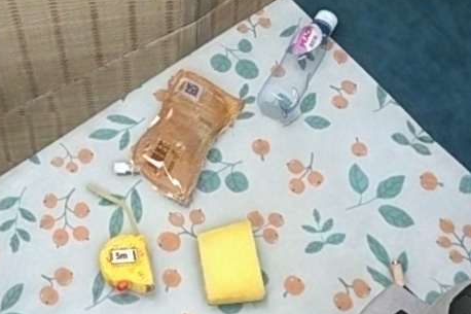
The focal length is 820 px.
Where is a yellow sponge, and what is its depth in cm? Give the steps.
Location: (241, 281)
Endpoints: (222, 227), (237, 303)
Size in pixels = √((237 − 222)² + (303 − 227)²) = 77 px
Actual size ≈ 9.4 cm
Depth = focal length × actual size / size in pixels = 820 × 9.4 / 77 = 100.1 cm
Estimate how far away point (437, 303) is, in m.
0.684
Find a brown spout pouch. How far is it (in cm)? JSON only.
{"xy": [192, 139], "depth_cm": 111.3}
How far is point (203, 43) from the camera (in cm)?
152.2
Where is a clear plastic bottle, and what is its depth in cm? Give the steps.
Location: (285, 90)
Endpoints: (281, 59), (312, 78)
Size in pixels = √((312 − 281)² + (78 − 59)²) = 36 px
Actual size ≈ 5.0 cm
Depth = focal length × actual size / size in pixels = 820 × 5.0 / 36 = 113.9 cm
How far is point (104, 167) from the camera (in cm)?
110.9
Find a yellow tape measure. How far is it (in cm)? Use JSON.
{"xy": [115, 269], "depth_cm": 100.1}
